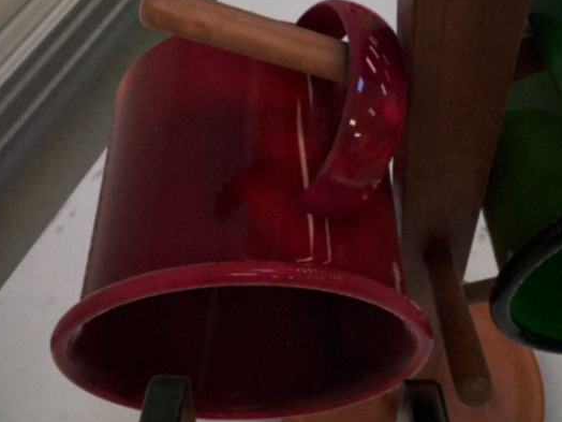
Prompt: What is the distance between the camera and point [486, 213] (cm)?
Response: ~18.9 centimetres

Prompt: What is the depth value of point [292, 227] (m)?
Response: ~0.151 metres

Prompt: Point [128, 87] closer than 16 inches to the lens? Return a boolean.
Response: true

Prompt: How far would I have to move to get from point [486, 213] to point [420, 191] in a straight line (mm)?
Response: ~23 millimetres

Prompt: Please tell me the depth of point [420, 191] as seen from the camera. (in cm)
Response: ~18.1 centimetres

